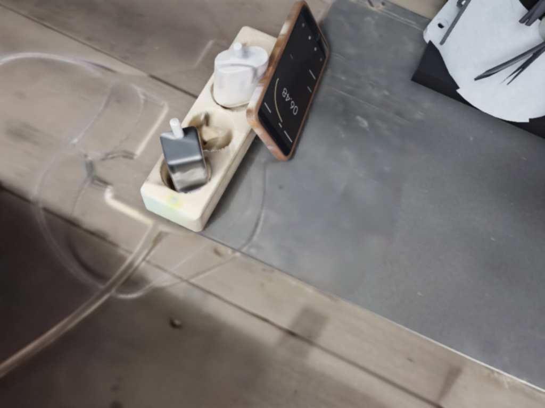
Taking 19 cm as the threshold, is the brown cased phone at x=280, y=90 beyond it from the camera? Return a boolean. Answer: true
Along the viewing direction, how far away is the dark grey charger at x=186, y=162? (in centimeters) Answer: Maybe 35.9 cm.
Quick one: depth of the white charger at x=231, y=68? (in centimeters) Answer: 38.9 cm from the camera.
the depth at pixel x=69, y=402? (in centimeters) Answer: Roughly 35.9 cm.
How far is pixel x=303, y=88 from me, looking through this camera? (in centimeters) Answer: 46.0 cm.
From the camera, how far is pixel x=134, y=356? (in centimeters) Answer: About 37.7 cm from the camera.
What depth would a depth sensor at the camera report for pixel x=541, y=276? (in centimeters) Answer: 43.6 cm or so.
